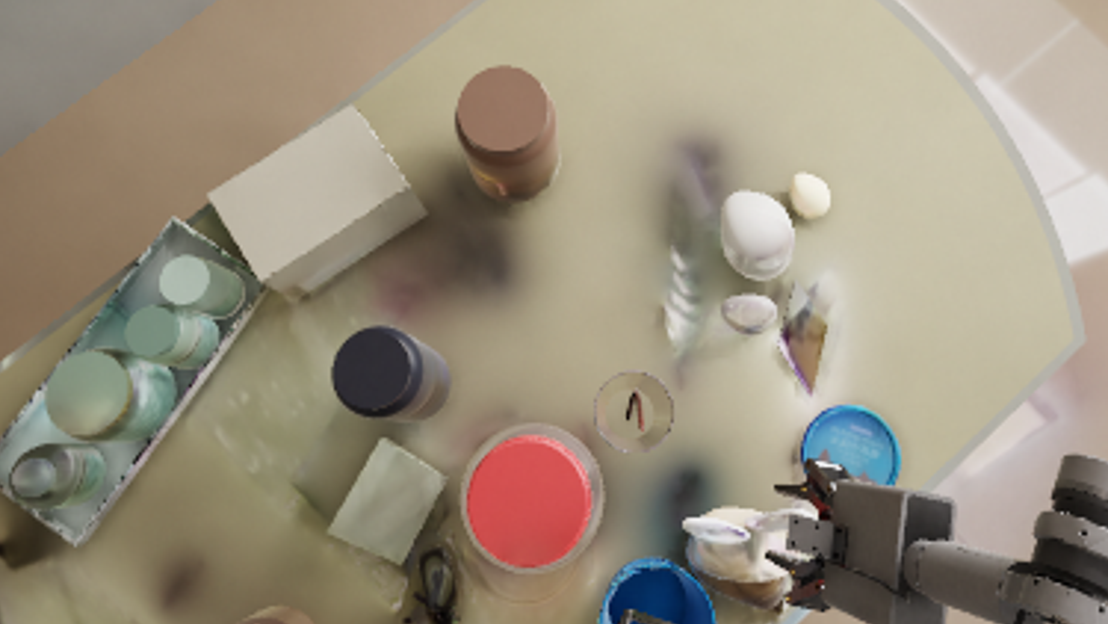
How wide does the large clear jar @ 509,516 measure?
11.7 centimeters
For this image, determine the depth of the small pale green jar @ 36,471.
95.1 centimeters
